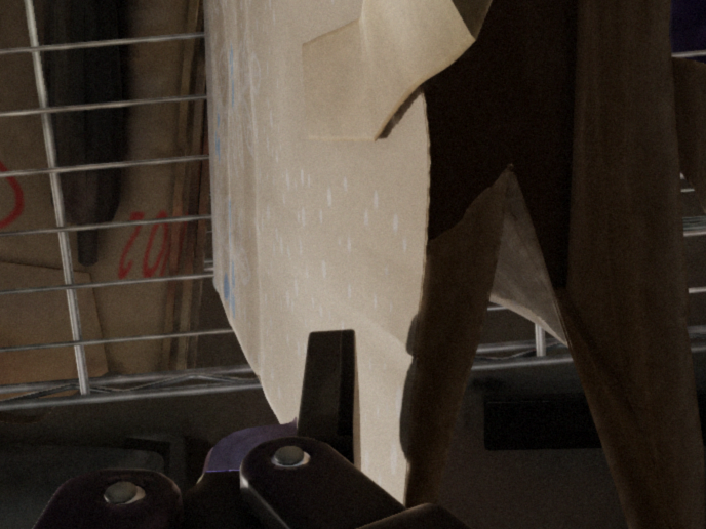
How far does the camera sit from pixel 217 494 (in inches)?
4.70

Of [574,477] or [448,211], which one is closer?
[448,211]

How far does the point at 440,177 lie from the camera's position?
497 millimetres

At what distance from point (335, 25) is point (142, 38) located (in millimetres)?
321

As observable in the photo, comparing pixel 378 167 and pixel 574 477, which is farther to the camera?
pixel 574 477

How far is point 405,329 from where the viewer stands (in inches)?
6.22

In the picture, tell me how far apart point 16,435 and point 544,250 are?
1.291 m

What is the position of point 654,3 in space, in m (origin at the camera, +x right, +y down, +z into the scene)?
(0.051, -0.044, 0.167)

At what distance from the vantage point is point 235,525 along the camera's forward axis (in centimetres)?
11.3

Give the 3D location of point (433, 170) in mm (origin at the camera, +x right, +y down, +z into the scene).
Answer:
(40, -47, 496)

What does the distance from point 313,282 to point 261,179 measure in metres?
0.084

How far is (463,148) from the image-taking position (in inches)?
19.42

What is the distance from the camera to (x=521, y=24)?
0.478 metres

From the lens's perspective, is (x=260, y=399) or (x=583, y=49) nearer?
(x=583, y=49)

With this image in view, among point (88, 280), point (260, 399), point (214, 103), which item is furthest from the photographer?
point (260, 399)

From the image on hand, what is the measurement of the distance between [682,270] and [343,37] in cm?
7.2

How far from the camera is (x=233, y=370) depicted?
552 mm

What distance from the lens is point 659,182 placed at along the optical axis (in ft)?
0.563

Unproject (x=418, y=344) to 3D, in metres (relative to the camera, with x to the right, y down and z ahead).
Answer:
(0.013, 0.016, 0.206)

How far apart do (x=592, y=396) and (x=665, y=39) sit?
66mm

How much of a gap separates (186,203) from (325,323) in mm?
586

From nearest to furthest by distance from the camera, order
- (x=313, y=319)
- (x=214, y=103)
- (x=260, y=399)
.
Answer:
(x=313, y=319) → (x=214, y=103) → (x=260, y=399)

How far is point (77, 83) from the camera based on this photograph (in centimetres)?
72.1
